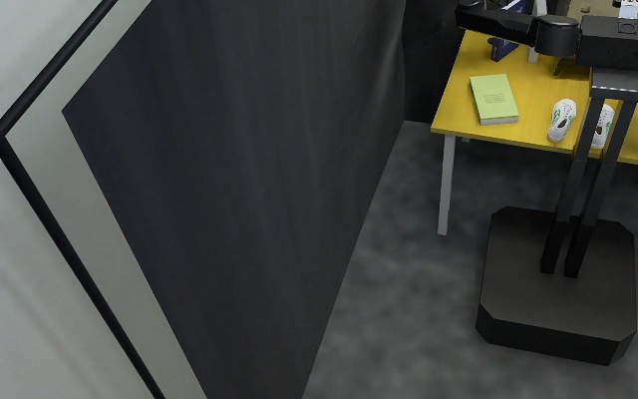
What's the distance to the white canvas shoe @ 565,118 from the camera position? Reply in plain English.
Somewhere near 2.66 m.
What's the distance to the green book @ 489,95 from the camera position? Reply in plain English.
Somewhere near 2.80 m.
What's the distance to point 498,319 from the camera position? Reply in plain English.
Somewhere near 2.71 m.
